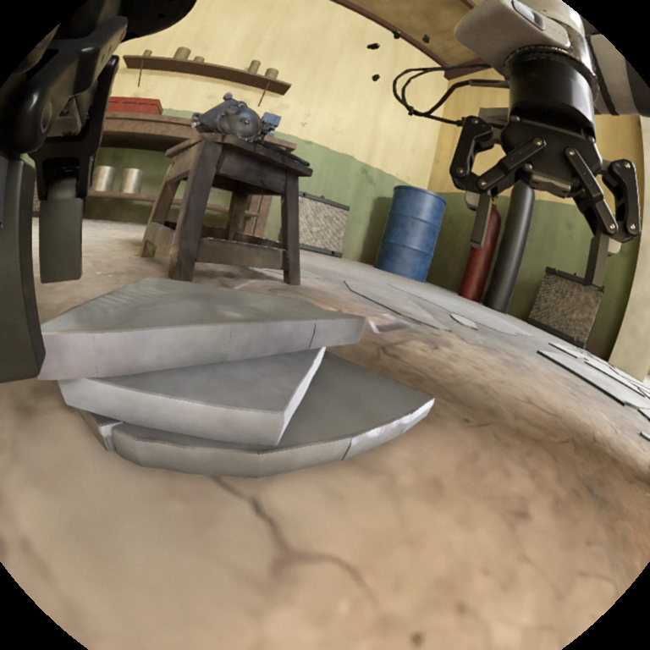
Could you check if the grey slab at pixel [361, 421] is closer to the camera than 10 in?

yes

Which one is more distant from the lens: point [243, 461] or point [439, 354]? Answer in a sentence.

Between point [243, 461] and point [439, 354], the object deeper in the scene is point [439, 354].

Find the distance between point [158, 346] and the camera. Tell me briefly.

The photo places point [158, 346] at a depth of 4.3 in.

